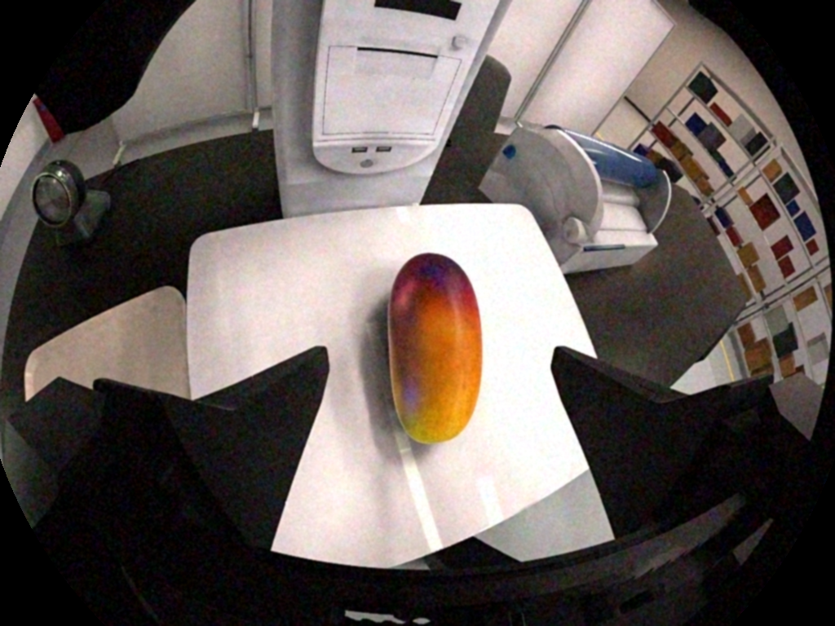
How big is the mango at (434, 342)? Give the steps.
Physical size ≈ 12.3 cm
Edges: (430, 252), (440, 442)
Size in the image = √((440 - 430)² + (442 - 252)²) = 190 px
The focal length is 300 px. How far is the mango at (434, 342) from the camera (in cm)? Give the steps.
Distance from the camera = focal length × physical size / size in the image = 300 × 12.3 / 190 = 19.4 cm
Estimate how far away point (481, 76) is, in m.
0.632
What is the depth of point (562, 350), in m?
0.101
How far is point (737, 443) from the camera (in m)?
0.032
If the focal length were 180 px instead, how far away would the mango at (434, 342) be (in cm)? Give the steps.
Distance from the camera = focal length × physical size / size in the image = 180 × 12.3 / 190 = 11.7 cm
